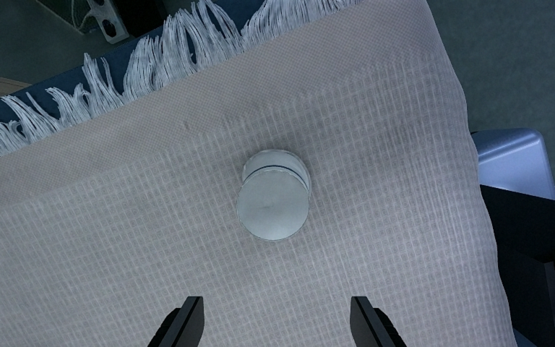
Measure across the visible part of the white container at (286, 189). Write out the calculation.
True size ~ 4.9 cm
Opposite edges: (238, 192), (309, 197)
Size in pixels = sqrt((309 - 238)**2 + (197 - 192)**2) = 71 px
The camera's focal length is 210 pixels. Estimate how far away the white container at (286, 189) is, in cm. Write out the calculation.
Distance from the camera = focal length * true size / size in pixels = 210 * 4.9 / 71 = 14.5 cm
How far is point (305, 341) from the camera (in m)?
0.26
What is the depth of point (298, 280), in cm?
24.3
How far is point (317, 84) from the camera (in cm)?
21.1
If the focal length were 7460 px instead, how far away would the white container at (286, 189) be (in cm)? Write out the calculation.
Distance from the camera = focal length * true size / size in pixels = 7460 * 4.9 / 71 = 514.8 cm
